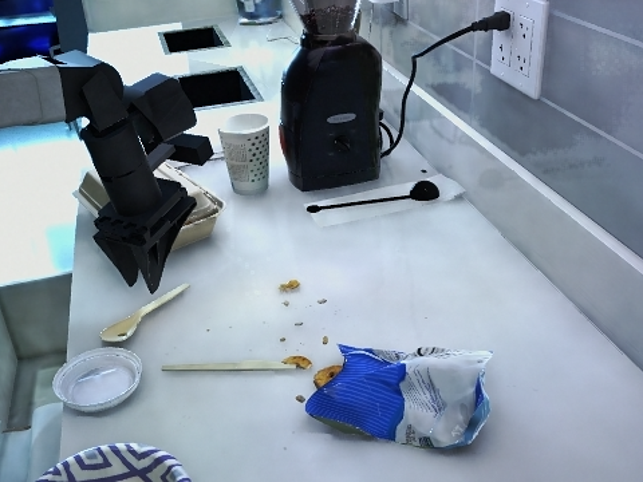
the white patterned paper cup @ [251, 165] depth from viewpoint	111.9 cm
nearer item, the open blue snack bag @ [394, 402] vs the black coffee grinder @ [340, 64]	the open blue snack bag
the napkin @ [332, 216] depth	107.3 cm
range to the small white plastic dish @ [77, 378]	77.9 cm
